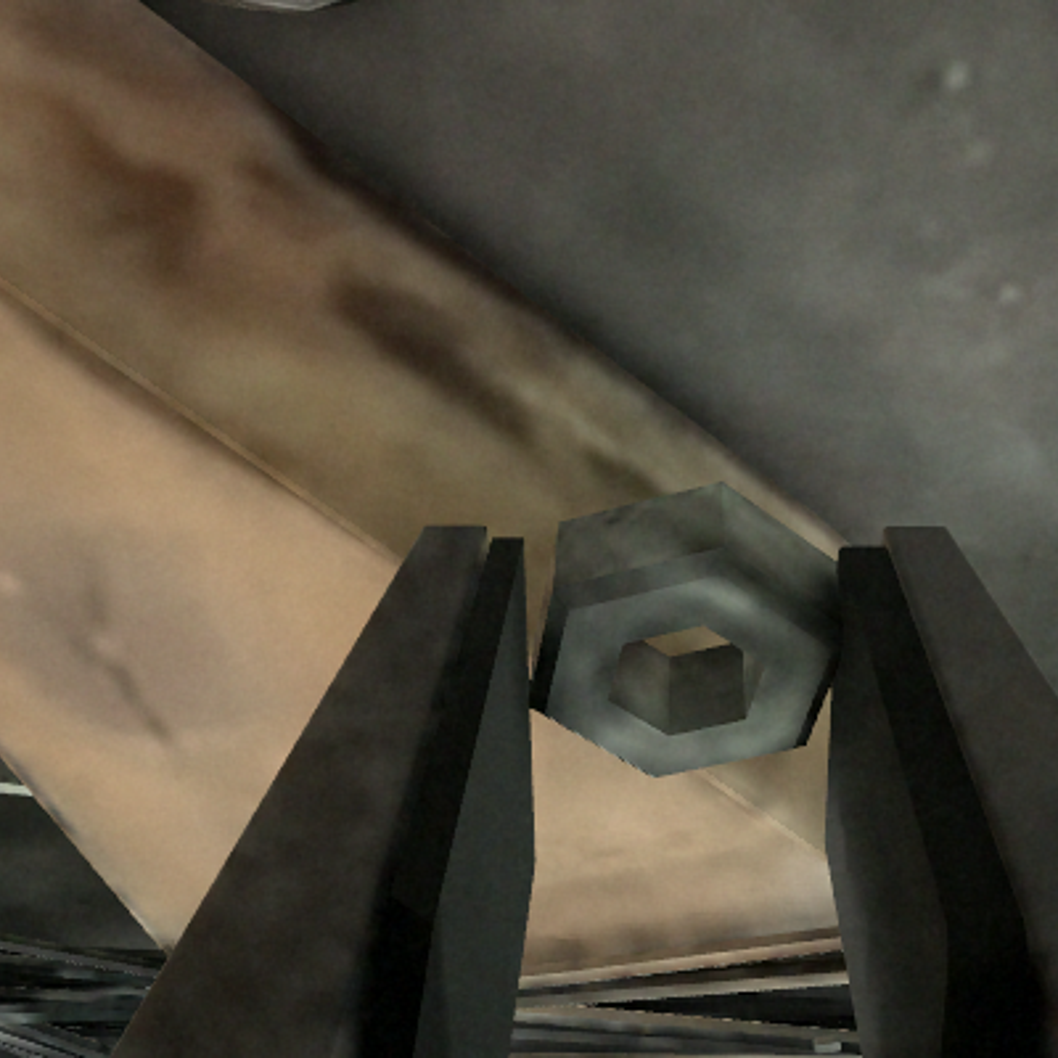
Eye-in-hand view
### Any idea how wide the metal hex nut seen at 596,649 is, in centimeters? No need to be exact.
2 centimeters, roughly.

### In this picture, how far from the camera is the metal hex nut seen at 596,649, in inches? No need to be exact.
Its depth is about 4 inches.

